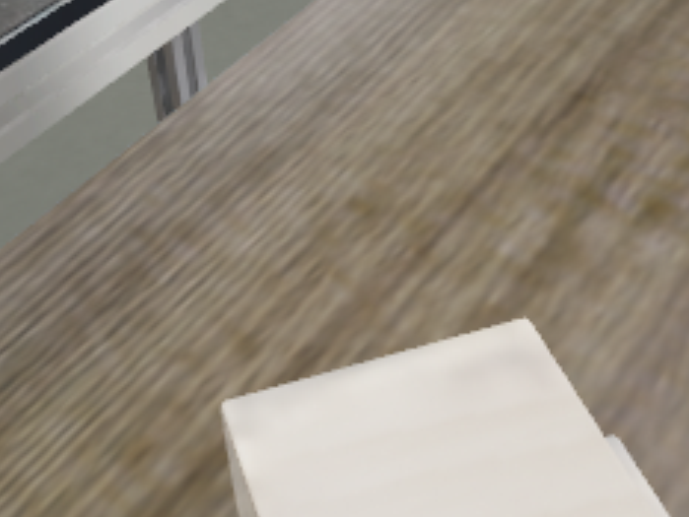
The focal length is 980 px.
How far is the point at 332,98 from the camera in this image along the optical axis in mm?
214

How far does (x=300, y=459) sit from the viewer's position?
0.268 feet

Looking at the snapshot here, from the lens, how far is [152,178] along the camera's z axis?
0.196 m

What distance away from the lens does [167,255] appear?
0.181 metres

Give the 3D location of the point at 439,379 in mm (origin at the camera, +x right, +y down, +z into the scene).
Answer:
(8, 11, 88)

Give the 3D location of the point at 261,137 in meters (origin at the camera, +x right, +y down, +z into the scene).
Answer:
(-0.017, -0.025, 0.205)

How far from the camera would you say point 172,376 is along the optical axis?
161 mm

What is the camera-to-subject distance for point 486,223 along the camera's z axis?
0.186m

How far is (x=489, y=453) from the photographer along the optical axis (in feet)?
0.269

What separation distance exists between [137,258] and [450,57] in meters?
0.088

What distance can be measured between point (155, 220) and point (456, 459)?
0.118 metres

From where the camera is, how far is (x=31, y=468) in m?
0.148

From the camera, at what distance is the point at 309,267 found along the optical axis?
17.8 cm

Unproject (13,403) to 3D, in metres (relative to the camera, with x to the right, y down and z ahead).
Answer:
(-0.054, 0.024, 0.157)
